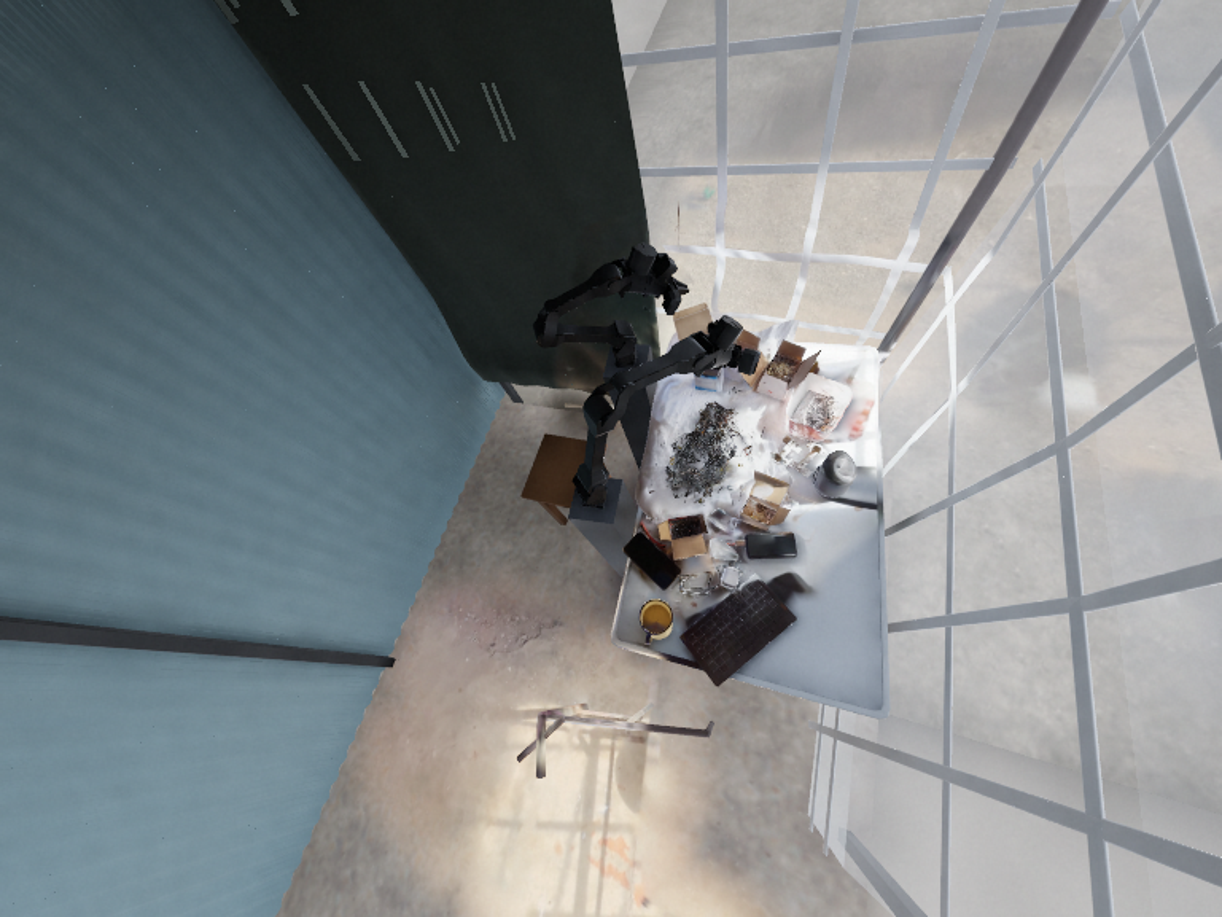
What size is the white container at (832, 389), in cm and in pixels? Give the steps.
Physical size ≈ 19.0 cm
Edge pixels: (804, 439), (828, 379)
Apparent size = √((828 - 804)² + (439 - 379)²) = 65 px
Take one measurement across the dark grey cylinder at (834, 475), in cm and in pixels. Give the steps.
Physical size ≈ 11.7 cm
Edge pixels: (819, 491), (852, 458)
Apparent size = √((852 - 819)² + (491 - 458)²) = 47 px
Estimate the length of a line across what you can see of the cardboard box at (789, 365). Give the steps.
Physical size ≈ 16.4 cm
Edge pixels: (773, 397), (801, 345)
Apparent size = √((801 - 773)² + (397 - 345)²) = 59 px
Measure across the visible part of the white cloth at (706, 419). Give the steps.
Physical size ≈ 37.0 cm
Edge pixels: (651, 417), (776, 423)
Apparent size = √((776 - 651)² + (423 - 417)²) = 125 px
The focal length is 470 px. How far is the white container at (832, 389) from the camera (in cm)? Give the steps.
Distance from the camera = focal length · physical size / apparent size = 470 · 19.0 / 65 = 137.4 cm
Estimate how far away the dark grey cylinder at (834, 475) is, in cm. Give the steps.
Distance from the camera = focal length · physical size / apparent size = 470 · 11.7 / 47 = 117.0 cm
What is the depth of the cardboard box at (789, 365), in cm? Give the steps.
Distance from the camera = focal length · physical size / apparent size = 470 · 16.4 / 59 = 130.6 cm
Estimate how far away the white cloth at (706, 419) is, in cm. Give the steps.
Distance from the camera = focal length · physical size / apparent size = 470 · 37.0 / 125 = 139.1 cm
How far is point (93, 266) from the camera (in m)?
1.072
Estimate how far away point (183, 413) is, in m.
1.275
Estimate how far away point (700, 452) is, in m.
1.361
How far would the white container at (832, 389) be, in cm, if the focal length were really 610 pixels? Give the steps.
Distance from the camera = focal length · physical size / apparent size = 610 · 19.0 / 65 = 178.3 cm
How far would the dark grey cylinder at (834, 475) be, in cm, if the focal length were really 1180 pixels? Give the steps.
Distance from the camera = focal length · physical size / apparent size = 1180 · 11.7 / 47 = 293.7 cm
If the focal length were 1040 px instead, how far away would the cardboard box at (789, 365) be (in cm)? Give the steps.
Distance from the camera = focal length · physical size / apparent size = 1040 · 16.4 / 59 = 289.1 cm
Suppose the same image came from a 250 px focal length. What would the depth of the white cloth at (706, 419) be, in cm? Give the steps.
Distance from the camera = focal length · physical size / apparent size = 250 · 37.0 / 125 = 74.0 cm
